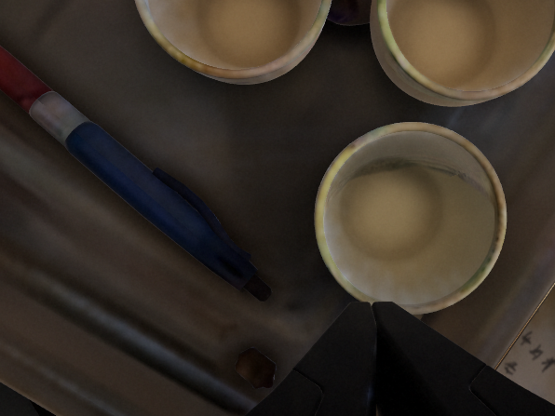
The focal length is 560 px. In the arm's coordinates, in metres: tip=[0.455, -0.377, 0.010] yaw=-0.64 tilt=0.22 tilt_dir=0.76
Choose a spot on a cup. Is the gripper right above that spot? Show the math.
Cup: pixel (379, 203)
Going straight down, the gripper lands at: (342, 260)
Offset right in the image ≈ 0.016 m
Offset up in the image ≈ 0.017 m
Image right, in the arm's axes = (cos(yaw), sin(yaw)) = (cos(-0.64), sin(-0.64)) = (0.802, -0.597)
Image up, in the arm's axes = (-sin(yaw), cos(yaw)) = (0.597, 0.802)
Move = offset right × image right + offset up × image up = 0.016 × (0.802, -0.597) + 0.017 × (0.597, 0.802) = (0.023, 0.004) m
Target = tip + move = (0.455, -0.377) + (0.023, 0.004) = (0.478, -0.373) m
Length of the move = √(0.023² + 0.004²) = 0.023 m
Lined up (within 0.02 m)? 0.023 ≥ 0.02, so no
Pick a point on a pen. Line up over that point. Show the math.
Pen: pixel (162, 195)
Going straight down, the gripper lands at: (342, 260)
Offset right in the image ≈ -0.063 m
Offset up in the image ≈ 0.022 m
Image right, in the arm's axes = (cos(yaw), sin(yaw)) = (cos(-0.64), sin(-0.64)) = (0.802, -0.597)
Image up, in the arm's axes = (-sin(yaw), cos(yaw)) = (0.597, 0.802)
Move = offset right × image right + offset up × image up = -0.063 × (0.802, -0.597) + 0.022 × (0.597, 0.802) = (-0.037, 0.055) m
Target = tip + move = (0.455, -0.377) + (-0.037, 0.055) = (0.418, -0.322) m
Length of the move = √((-0.037)² + 0.055²) = 0.066 m
Already lined up (within 0.02 m)? 0.066 ≥ 0.02, so no
